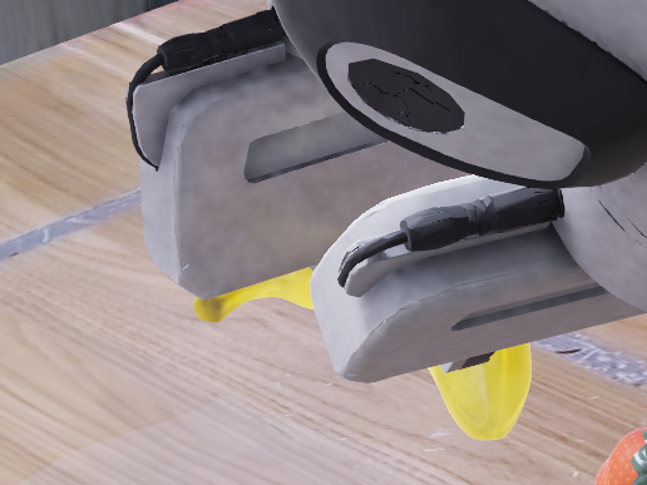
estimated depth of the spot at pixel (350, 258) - 91 cm.
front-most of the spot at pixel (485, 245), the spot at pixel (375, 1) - The spot at pixel (375, 1).
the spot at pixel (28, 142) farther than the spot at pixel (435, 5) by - 97 cm.
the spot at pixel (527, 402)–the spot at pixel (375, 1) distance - 65 cm.
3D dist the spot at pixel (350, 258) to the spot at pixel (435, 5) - 13 cm.
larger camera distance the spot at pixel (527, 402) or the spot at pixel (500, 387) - The spot at pixel (527, 402).
